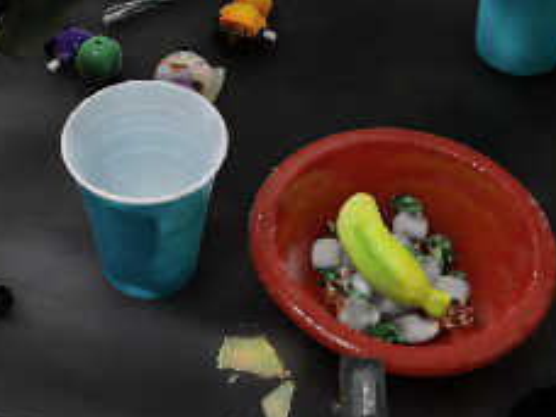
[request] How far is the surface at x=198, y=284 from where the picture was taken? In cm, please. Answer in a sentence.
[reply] The distance between the camera and the surface at x=198, y=284 comes out to 70.7cm.
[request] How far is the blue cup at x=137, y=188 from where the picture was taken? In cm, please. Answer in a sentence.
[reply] The distance between the camera and the blue cup at x=137, y=188 comes out to 70.9cm.
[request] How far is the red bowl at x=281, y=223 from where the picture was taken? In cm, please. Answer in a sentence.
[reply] The distance between the camera and the red bowl at x=281, y=223 comes out to 69.2cm.
